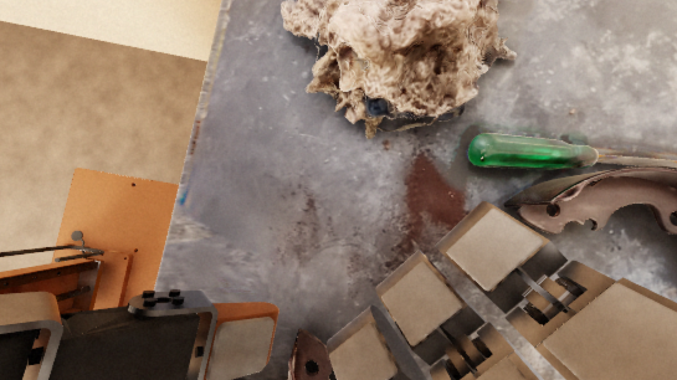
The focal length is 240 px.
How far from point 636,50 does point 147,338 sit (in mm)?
375

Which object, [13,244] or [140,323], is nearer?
[140,323]

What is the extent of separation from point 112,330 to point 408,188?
17.4cm

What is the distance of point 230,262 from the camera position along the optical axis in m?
0.179

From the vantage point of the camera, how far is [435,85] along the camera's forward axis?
0.494 ft

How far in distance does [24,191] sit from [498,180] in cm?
159.7

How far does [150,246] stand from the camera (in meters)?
0.650

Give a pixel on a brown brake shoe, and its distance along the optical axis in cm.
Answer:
(667,188), 16.3 cm

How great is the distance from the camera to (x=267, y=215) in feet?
0.602

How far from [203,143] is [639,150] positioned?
1.151ft

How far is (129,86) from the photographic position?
1.033 metres

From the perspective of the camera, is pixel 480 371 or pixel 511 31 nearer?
pixel 480 371

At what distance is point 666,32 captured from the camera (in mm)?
202

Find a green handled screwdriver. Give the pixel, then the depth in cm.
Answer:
(503, 147), 16.3 cm

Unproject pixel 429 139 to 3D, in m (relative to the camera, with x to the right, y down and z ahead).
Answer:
(0.073, -0.039, 0.190)

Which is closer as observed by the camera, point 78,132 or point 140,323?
point 140,323

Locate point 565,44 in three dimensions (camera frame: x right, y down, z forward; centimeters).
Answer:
(19.0, -12.1, 20.0)

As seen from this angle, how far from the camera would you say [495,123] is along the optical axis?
192mm

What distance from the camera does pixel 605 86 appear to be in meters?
0.196
